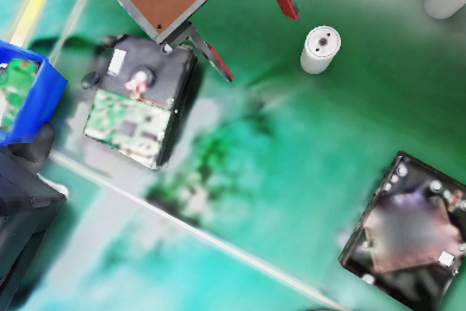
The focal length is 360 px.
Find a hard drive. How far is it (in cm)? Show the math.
Position in the image: (420, 204)
Edges: (382, 291), (448, 176)
Size in pixels = sqrt((448 - 382)^2 + (291 - 176)^2) = 133 px
Real size ≈ 13.7 cm
Depth = focal length * real size / size in pixels = 360 * 13.7 / 133 = 37.1 cm
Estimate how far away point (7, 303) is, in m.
0.44
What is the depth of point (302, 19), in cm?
43.1
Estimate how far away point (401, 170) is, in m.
0.38
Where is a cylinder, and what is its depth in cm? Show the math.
Position in the image: (314, 56)
Edges: (305, 45), (334, 55)
Size in pixels = sqrt((334 - 305)^2 + (55 - 45)^2) = 31 px
Real size ≈ 3.1 cm
Depth = focal length * real size / size in pixels = 360 * 3.1 / 31 = 36.0 cm
